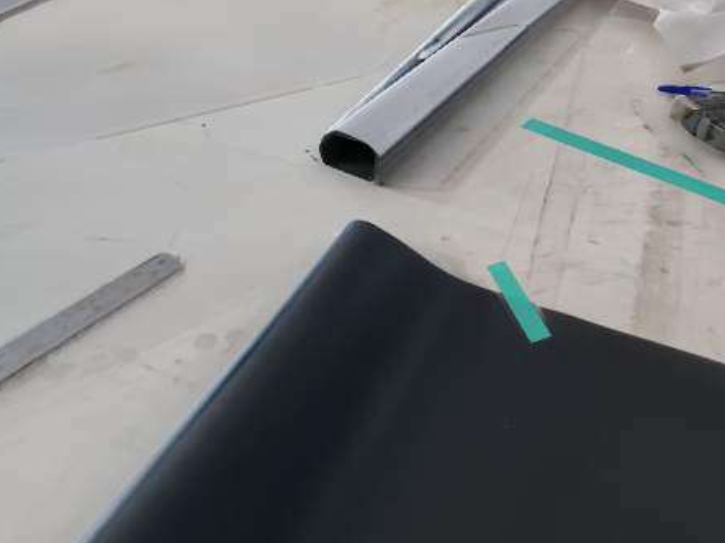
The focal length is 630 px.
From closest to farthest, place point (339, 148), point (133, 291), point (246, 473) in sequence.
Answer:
point (246, 473), point (133, 291), point (339, 148)

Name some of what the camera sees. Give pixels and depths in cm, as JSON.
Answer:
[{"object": "crumpled white sheet", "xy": [678, 8], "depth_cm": 89.2}]

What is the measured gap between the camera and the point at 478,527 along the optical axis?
335 millimetres

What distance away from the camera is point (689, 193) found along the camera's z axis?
564 millimetres

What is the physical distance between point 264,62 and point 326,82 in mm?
88

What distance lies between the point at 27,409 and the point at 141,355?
72 millimetres

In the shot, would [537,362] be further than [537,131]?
No

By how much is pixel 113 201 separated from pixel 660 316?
43.5 centimetres

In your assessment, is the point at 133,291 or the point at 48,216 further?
the point at 48,216

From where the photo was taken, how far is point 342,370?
38.8cm

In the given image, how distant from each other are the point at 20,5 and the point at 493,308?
2.585 ft

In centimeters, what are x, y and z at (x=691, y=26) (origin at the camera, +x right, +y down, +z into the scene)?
(37.7, -28.2, 73.1)

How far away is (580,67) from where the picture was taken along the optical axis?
74.4cm

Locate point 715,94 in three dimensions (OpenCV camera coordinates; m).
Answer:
(0.381, -0.193, 0.692)

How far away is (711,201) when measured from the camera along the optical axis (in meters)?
0.556

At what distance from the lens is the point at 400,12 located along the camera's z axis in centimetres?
85.6

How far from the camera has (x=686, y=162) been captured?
0.601m

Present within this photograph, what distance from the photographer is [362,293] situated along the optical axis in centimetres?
42.6
